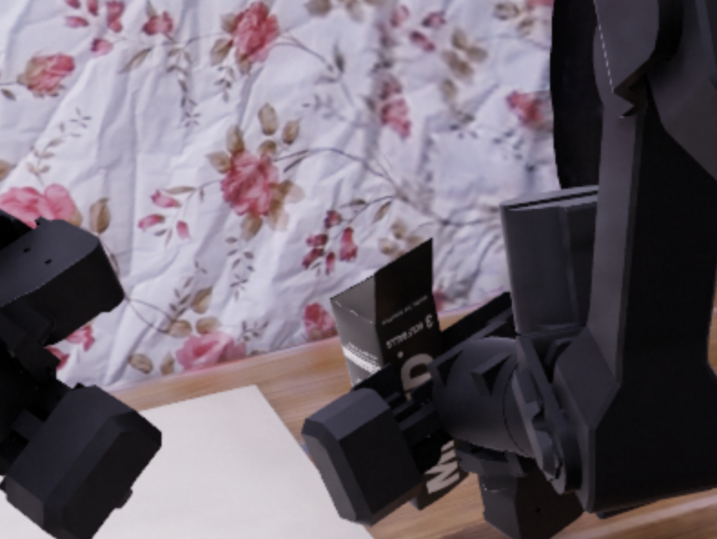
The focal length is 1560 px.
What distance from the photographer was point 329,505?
1.00 m

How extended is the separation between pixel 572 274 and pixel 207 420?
554mm

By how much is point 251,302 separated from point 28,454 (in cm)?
75.3

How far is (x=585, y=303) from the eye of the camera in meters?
0.69

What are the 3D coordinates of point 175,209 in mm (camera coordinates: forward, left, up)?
(1364, 160, 52)

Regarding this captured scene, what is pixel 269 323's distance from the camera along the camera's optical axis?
140.9cm

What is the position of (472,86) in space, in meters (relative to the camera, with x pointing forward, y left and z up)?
(1.455, -0.106, 0.169)

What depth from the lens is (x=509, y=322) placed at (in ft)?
2.71

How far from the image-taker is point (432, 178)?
1461 mm

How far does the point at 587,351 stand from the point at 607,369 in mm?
18

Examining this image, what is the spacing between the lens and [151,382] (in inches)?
53.55

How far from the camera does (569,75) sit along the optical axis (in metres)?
1.55

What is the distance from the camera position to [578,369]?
2.101ft

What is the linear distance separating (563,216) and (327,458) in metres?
0.18

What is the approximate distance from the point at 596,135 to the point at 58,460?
101.0 cm

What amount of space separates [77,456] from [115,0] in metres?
0.74

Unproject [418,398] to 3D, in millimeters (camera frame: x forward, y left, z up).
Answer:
(799, -31, -66)

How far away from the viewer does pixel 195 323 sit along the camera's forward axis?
1.39 m
